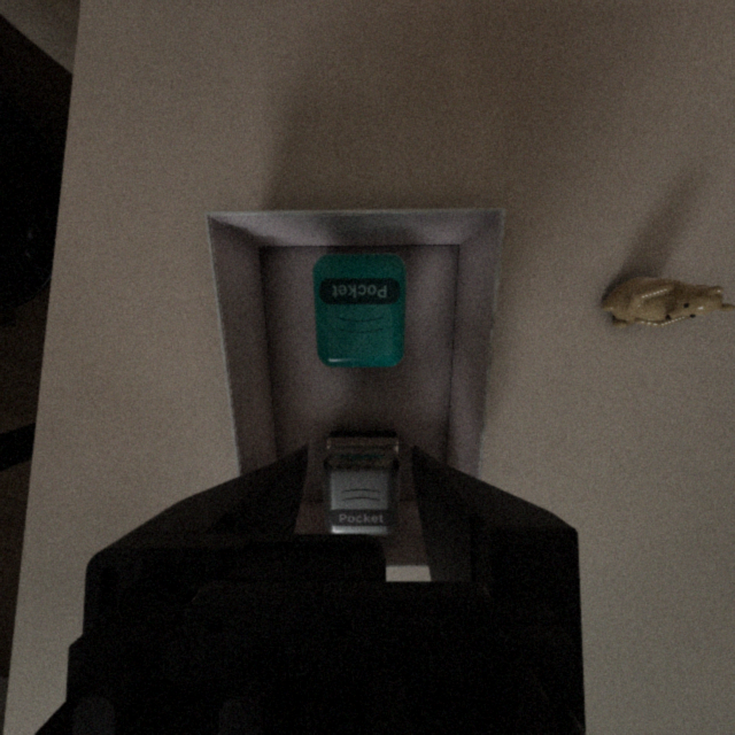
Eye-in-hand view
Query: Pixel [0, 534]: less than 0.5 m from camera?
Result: No.
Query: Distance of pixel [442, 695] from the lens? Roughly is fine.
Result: Pixel [442, 695] sits about 0.04 m away.
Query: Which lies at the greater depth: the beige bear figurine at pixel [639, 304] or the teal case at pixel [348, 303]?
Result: The beige bear figurine is the more distant one.
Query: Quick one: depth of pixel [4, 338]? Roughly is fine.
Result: About 0.90 m from the camera.
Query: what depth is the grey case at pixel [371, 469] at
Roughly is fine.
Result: Somewhere near 0.13 m.
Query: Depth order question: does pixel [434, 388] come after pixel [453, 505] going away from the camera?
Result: Yes.
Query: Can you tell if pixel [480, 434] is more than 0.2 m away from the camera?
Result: No.
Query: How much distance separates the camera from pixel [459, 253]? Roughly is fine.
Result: Maybe 0.14 m.
